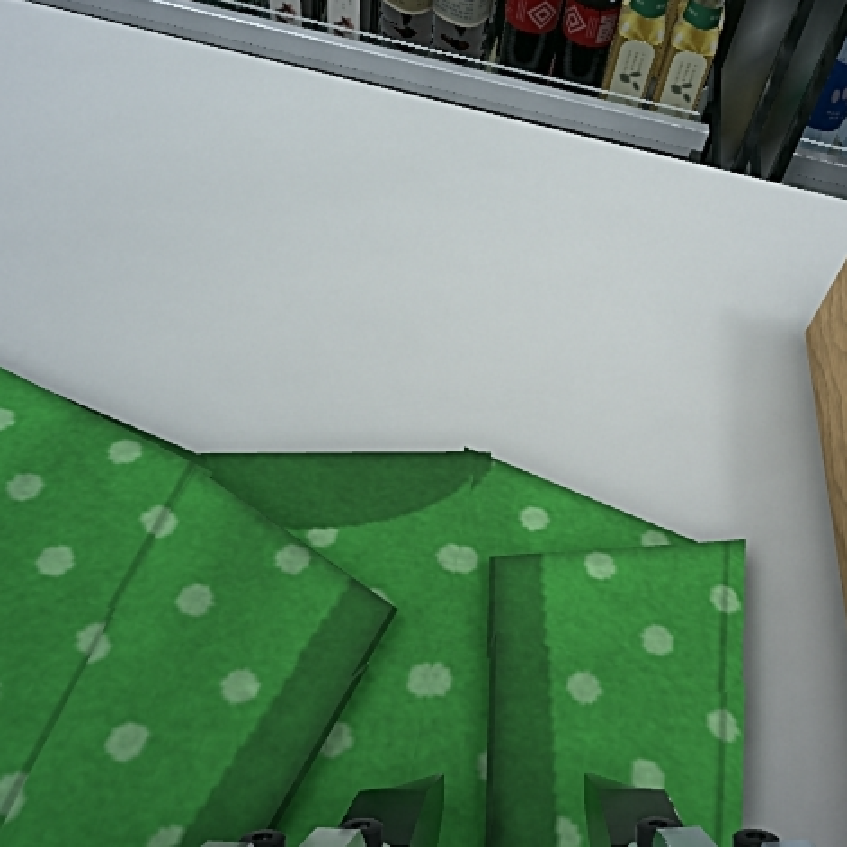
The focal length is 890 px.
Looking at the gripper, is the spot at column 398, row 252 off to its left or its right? Left
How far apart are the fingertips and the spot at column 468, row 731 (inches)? Approx. 1.1 in
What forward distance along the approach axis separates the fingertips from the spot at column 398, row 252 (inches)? Approx. 5.1 in
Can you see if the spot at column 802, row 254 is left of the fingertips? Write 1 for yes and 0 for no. 0
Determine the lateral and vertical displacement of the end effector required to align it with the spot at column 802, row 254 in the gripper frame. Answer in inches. Right: 4.7 in and up: 6.5 in
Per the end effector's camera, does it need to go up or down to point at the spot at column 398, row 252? Up
